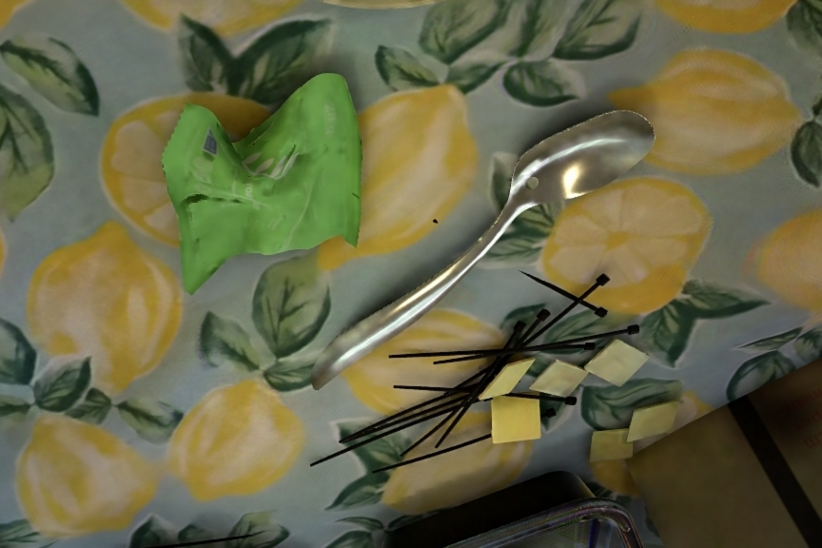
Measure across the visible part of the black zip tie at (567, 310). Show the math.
Actual size ~ 4.7 cm
Endpoints: (532, 341), (607, 276)
Apparent size = sqrt((607 - 532)**2 + (341 - 276)**2) = 99 px
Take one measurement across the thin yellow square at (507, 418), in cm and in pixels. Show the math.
Actual size ~ 2.5 cm
Endpoints: (490, 419), (540, 417)
Apparent size = sqrt((540 - 490)**2 + (419 - 417)**2) = 50 px
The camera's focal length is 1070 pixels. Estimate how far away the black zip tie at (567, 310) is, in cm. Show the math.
Distance = focal length * actual size / apparent size = 1070 * 4.7 / 99 = 50.8 cm
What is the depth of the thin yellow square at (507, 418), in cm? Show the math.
Distance = focal length * actual size / apparent size = 1070 * 2.5 / 50 = 53.5 cm
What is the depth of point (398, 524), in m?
0.590
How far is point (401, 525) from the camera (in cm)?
59.1
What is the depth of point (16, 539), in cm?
53.4
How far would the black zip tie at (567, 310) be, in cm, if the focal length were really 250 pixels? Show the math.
Distance = focal length * actual size / apparent size = 250 * 4.7 / 99 = 11.9 cm
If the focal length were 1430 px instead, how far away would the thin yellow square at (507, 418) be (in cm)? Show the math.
Distance = focal length * actual size / apparent size = 1430 * 2.5 / 50 = 71.5 cm
